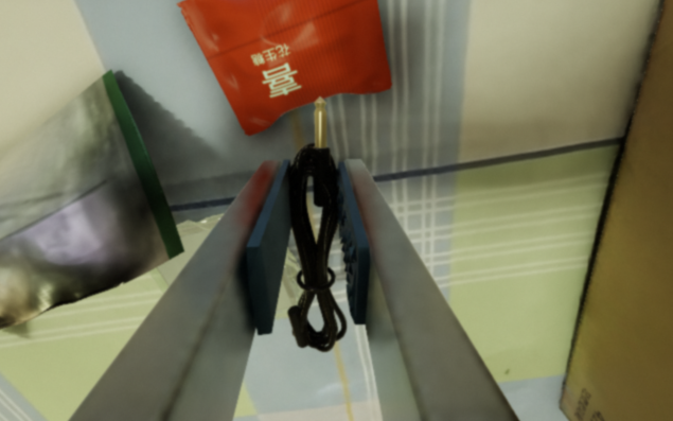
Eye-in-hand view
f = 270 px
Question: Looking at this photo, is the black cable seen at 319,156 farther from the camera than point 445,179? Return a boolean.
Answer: false

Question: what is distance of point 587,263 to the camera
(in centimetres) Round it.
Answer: 16 cm

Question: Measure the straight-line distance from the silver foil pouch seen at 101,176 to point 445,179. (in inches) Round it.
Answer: 6 in

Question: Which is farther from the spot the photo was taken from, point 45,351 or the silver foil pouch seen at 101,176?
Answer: point 45,351

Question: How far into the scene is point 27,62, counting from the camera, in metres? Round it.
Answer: 0.11 m

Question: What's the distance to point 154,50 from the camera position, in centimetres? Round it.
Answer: 11 cm

